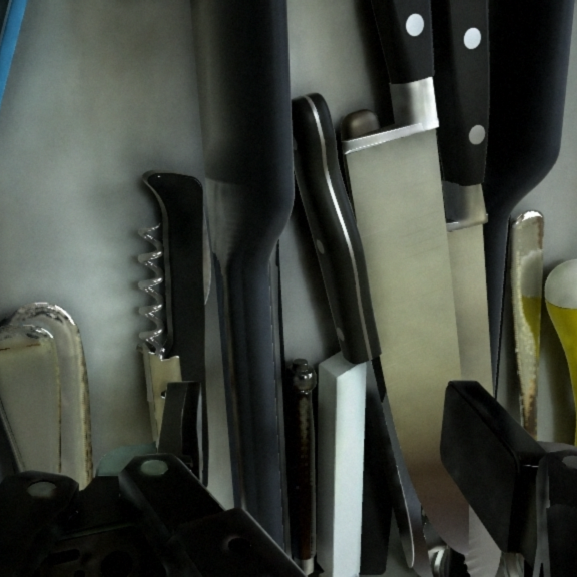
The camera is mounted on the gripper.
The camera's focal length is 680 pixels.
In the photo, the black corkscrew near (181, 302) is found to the left of the gripper.
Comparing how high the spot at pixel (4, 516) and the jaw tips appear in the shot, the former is lower.
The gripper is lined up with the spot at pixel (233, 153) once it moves 2 cm to the left and 6 cm up.
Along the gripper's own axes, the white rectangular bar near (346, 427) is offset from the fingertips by 3 cm to the right, 5 cm down and 9 cm forward.
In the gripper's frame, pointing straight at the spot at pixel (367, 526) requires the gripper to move down.
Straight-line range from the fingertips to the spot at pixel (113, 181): 11 cm.
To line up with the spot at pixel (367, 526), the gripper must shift right.
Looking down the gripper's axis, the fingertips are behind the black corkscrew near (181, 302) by 7 cm.
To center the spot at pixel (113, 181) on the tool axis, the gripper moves 6 cm to the left and 5 cm up.
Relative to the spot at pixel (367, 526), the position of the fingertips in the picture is higher.
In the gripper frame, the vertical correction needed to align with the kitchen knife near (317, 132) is 6 cm up.
